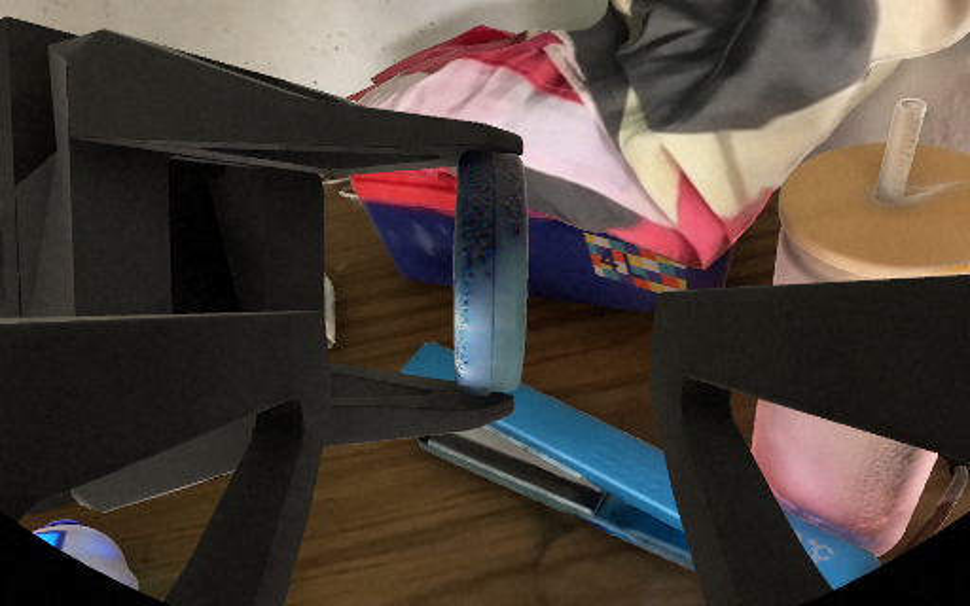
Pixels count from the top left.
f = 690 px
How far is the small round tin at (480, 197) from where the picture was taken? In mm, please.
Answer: Depth: 107 mm.
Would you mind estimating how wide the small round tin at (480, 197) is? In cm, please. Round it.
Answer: About 1 cm.
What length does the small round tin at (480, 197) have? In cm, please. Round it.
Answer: It comes to about 4 cm.
